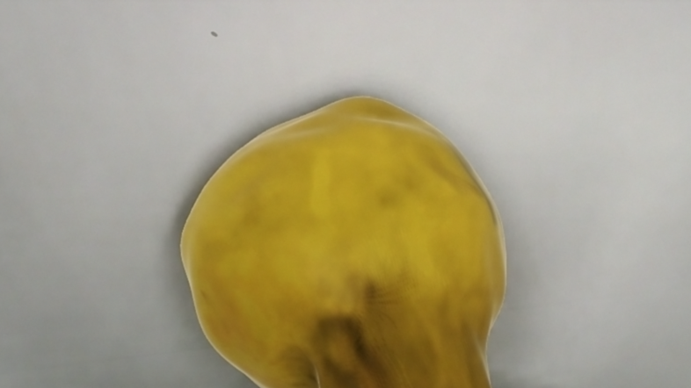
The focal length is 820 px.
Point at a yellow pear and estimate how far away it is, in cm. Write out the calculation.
Location: (323, 271)
Edges: (220, 167), (486, 355)
Span in pixels = √((486 - 220)² + (355 - 167)²) = 326 px
Real span ≈ 6.9 cm
Distance from the camera = focal length · real span / span in pixels = 820 · 6.9 / 326 = 17.4 cm
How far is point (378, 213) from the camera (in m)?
0.164
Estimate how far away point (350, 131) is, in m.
0.175
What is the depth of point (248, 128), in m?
0.207
